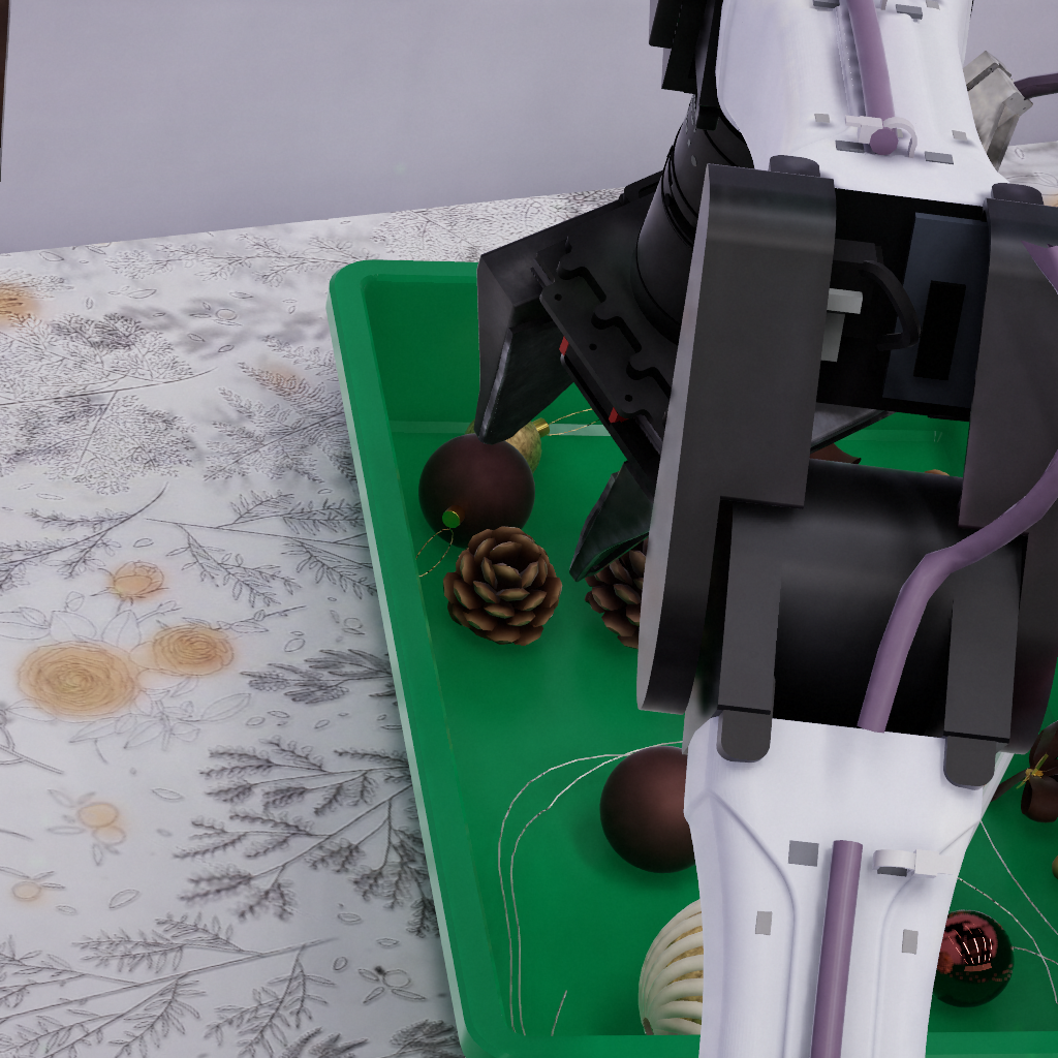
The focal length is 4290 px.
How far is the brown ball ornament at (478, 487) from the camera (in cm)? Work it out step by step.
True size ≈ 3.9 cm
Edge pixels: (422, 514), (527, 464)
Apparent size = √((527 − 422)² + (514 − 464)²) = 116 px
Distance = focal length × true size ÷ apparent size = 4290 × 3.9 ÷ 116 = 144.2 cm
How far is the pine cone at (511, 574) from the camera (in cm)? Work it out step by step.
True size ≈ 3.8 cm
Edge pixels: (475, 634), (533, 538)
Apparent size = √((533 − 475)² + (634 − 538)²) = 112 px
Distance = focal length × true size ÷ apparent size = 4290 × 3.8 ÷ 112 = 145.6 cm
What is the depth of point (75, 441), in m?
1.496
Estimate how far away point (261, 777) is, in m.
1.368
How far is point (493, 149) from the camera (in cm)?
164.5
